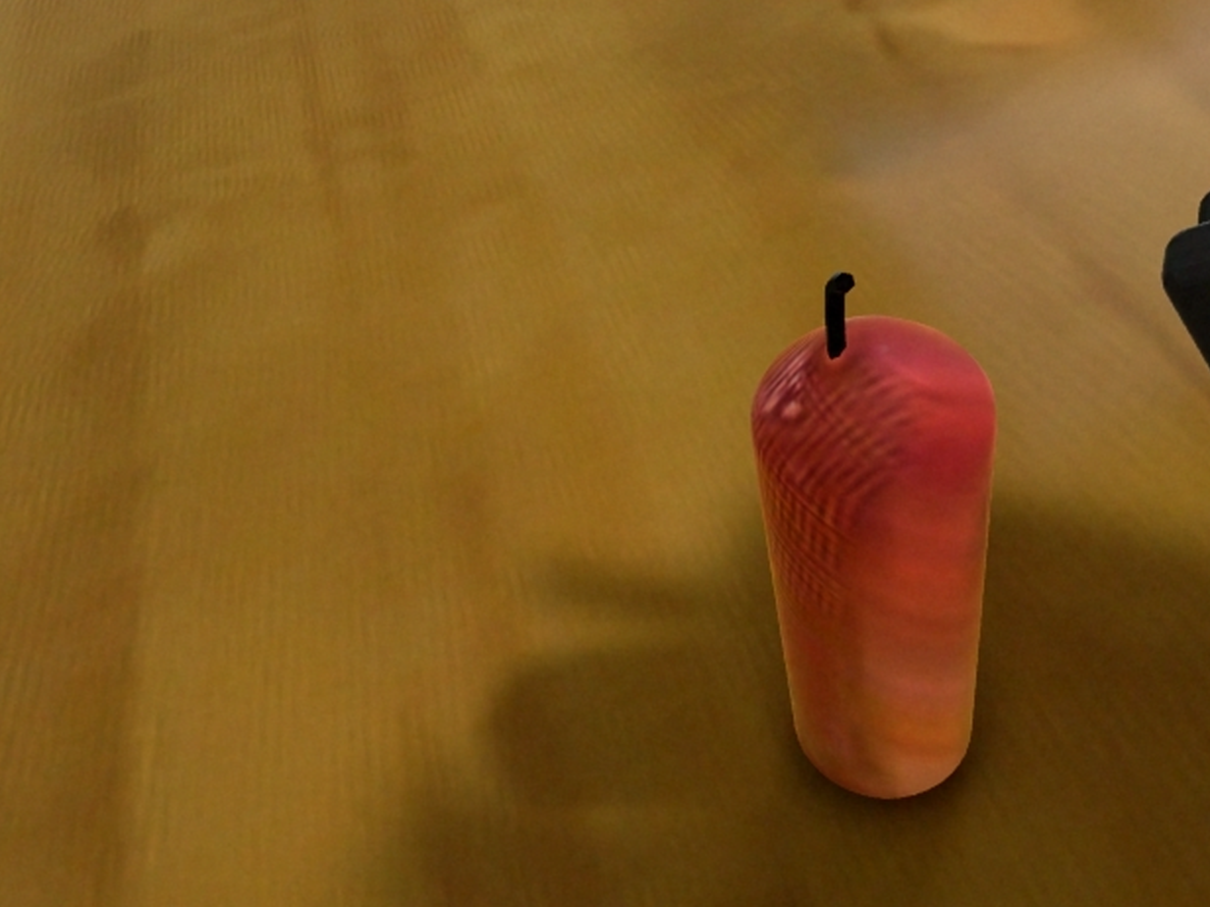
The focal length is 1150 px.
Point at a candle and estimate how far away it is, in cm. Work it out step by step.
Pixel: (912, 540)
Endpoints: (764, 526), (987, 545)
Size in pixels = √((987 − 764)² + (545 − 526)²) = 224 px
Real size ≈ 2.5 cm
Distance from the camera = focal length × real size ÷ size in pixels = 1150 × 2.5 ÷ 224 = 12.8 cm
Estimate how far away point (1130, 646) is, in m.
0.175
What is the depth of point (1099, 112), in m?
0.255
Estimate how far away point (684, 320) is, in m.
0.243
